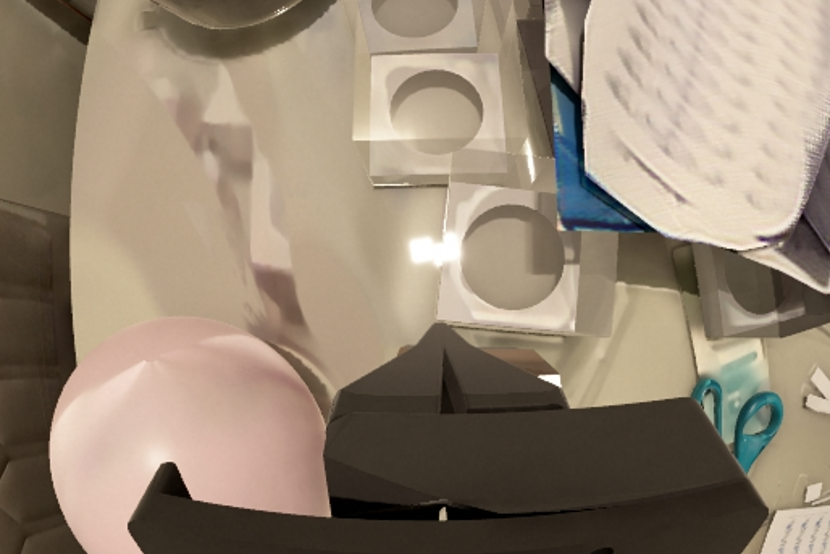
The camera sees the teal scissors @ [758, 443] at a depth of 28.8 cm.
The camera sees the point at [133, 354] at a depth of 18.7 cm.
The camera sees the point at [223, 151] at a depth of 35.2 cm.
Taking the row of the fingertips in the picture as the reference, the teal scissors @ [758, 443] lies below it.
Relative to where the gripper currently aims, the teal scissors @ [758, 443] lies 25.5 cm to the right and 16.7 cm down.
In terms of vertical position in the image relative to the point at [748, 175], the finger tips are further down.
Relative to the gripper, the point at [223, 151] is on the left.
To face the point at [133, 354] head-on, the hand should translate 13.8 cm to the left and 2.9 cm down.
